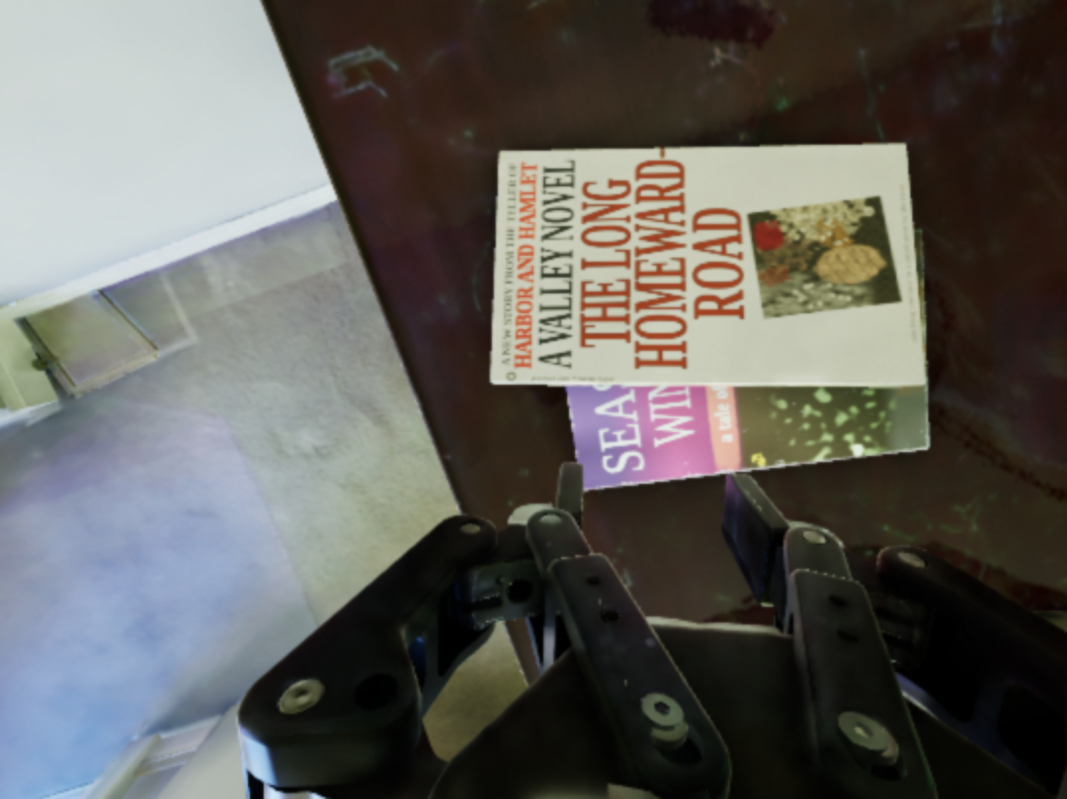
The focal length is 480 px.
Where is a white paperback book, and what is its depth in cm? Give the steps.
Location: (831, 284)
Opposite edges: (496, 264), (916, 264)
Apparent span = 916 - 496 = 420 px
Real span ~ 17.7 cm
Distance from the camera = focal length * real span / apparent span = 480 * 17.7 / 420 = 20.2 cm
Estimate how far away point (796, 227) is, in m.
0.21
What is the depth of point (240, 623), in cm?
116.7
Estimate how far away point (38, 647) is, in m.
1.19
